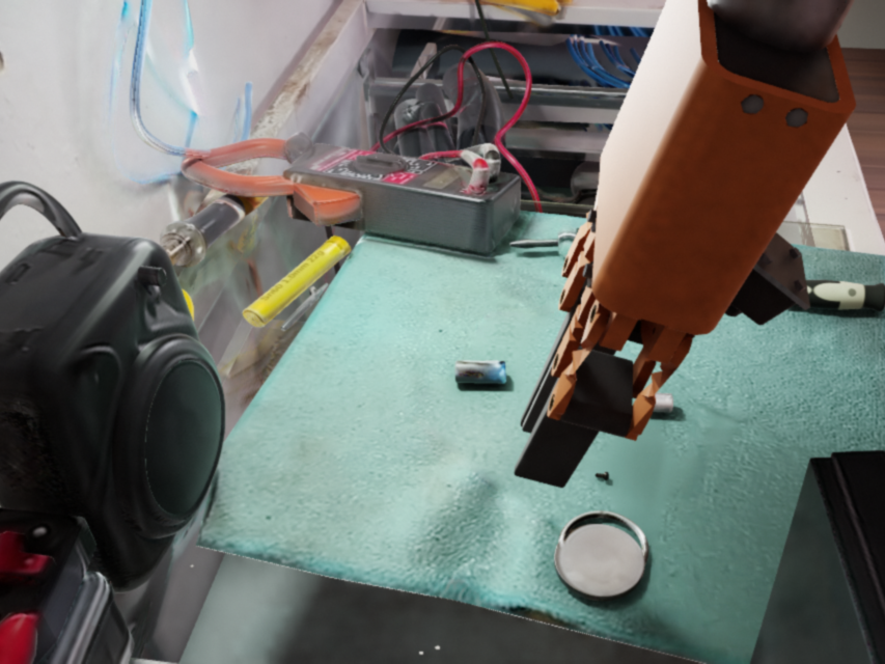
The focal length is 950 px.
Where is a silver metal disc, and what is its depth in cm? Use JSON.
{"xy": [587, 564], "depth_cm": 41.2}
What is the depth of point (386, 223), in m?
0.608
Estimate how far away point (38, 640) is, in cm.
33.0
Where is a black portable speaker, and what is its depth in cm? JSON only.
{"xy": [45, 377], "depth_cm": 33.5}
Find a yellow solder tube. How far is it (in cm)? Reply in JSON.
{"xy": [326, 260], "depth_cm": 58.6}
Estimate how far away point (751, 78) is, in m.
0.226
